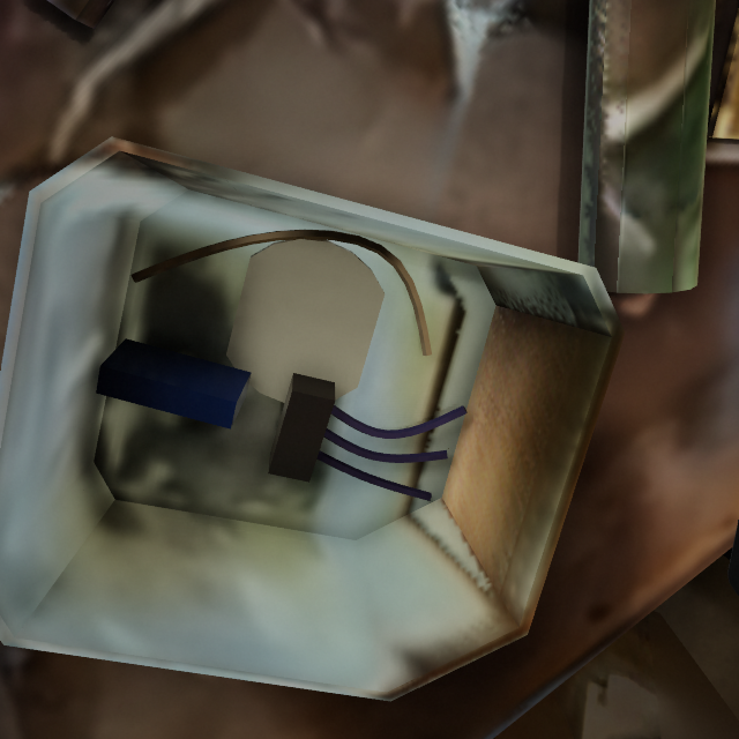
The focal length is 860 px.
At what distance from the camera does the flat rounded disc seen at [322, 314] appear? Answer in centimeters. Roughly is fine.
approximately 12 centimeters
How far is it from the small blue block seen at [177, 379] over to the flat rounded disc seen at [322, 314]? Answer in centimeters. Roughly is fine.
approximately 2 centimeters
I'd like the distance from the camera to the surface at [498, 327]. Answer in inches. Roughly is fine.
approximately 5 inches
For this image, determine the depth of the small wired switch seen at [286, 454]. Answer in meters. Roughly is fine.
approximately 0.12 meters
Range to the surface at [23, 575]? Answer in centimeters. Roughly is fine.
approximately 10 centimeters
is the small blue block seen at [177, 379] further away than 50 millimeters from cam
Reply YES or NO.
YES
